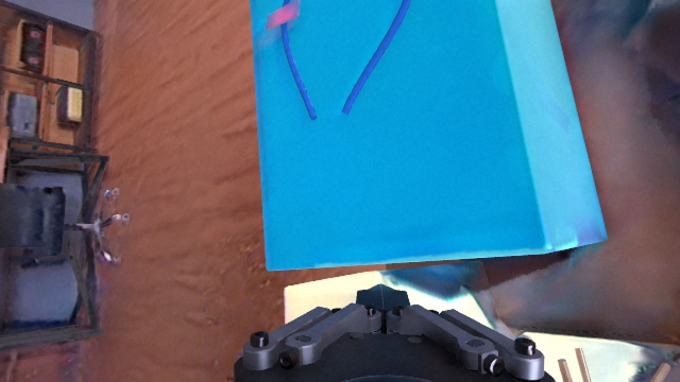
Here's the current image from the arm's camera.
How far off is point (339, 107) from the blue cord @ (287, 10)?

10.7 cm

Estimate how far from the lens point (371, 238) is.

24.8 cm

closest to cam between point (451, 195) and point (374, 184)?

point (451, 195)

Is point (339, 107) nearer the camera than point (510, 55) is?

no

